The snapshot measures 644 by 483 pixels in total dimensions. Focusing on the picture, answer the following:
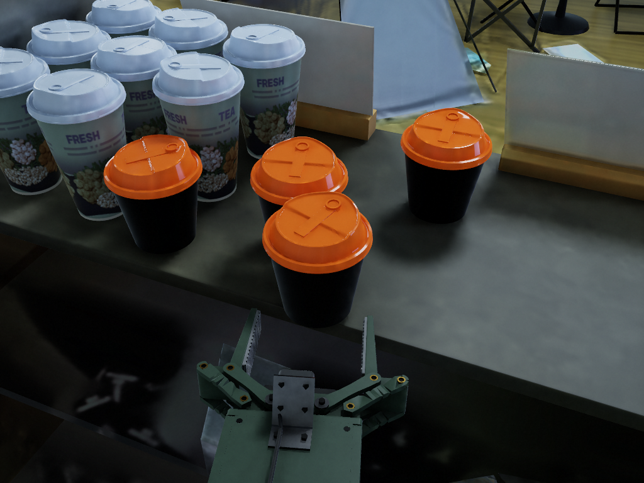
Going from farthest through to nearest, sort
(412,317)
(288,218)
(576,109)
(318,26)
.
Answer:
(318,26) → (576,109) → (412,317) → (288,218)

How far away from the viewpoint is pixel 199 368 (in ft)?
1.583

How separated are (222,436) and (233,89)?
0.357 meters

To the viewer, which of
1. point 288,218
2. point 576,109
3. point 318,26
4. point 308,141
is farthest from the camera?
point 318,26

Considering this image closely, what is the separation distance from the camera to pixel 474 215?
0.711m

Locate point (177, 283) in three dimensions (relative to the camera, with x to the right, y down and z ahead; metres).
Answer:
(-0.142, 0.042, 0.640)

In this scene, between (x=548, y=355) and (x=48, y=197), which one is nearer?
(x=548, y=355)

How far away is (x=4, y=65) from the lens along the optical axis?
0.664 meters

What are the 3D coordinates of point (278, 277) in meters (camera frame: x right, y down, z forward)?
(-0.037, 0.030, 0.553)

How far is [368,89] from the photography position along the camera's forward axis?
2.635 feet

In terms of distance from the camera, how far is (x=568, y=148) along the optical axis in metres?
0.745

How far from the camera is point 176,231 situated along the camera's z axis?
643 mm

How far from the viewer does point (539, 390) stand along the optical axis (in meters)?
0.534

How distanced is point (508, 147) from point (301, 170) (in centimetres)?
29.3

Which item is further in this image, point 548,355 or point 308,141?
point 308,141

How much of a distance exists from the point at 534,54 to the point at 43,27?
0.543 metres

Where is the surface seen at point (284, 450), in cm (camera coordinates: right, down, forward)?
(-2.4, 13.3, 41.6)

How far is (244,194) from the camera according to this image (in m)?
0.742

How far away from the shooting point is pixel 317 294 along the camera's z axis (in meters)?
0.543

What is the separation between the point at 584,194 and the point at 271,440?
19.59 inches

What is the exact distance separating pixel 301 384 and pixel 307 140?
0.283 meters

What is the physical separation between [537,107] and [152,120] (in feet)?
1.402
